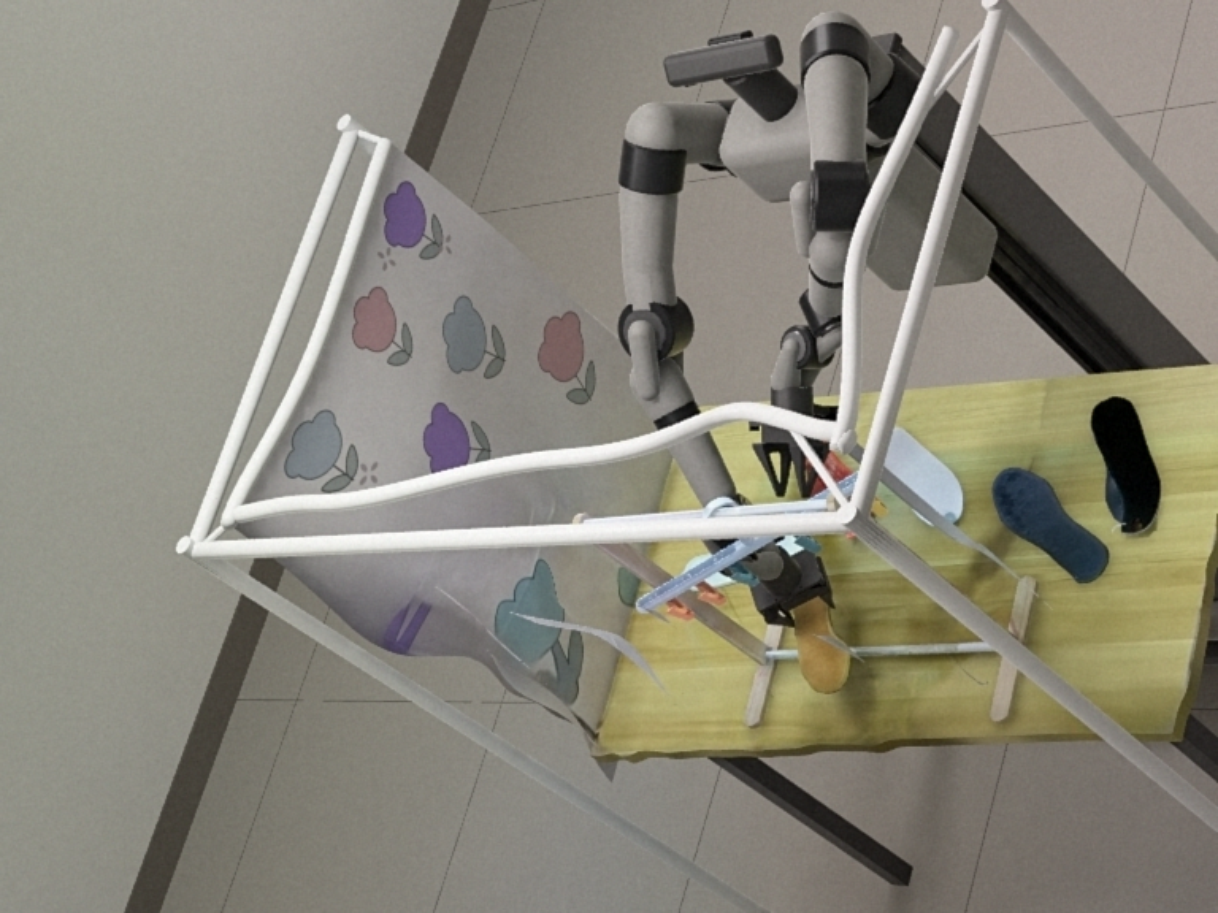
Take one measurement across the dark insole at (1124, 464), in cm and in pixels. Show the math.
Real span ≈ 6.8 cm
Endpoints: (1105, 468), (1152, 459)
Span in pixels = √((1152 - 1105)² + (468 - 459)²) = 48 px
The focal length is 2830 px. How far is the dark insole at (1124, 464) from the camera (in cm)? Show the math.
Depth = focal length · real span / span in pixels = 2830 · 6.8 / 48 = 400.9 cm
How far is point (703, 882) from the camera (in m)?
4.488
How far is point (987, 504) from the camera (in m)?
3.978
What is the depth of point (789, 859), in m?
4.883
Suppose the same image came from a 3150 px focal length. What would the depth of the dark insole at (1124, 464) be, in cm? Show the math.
Depth = focal length · real span / span in pixels = 3150 · 6.8 / 48 = 446.2 cm
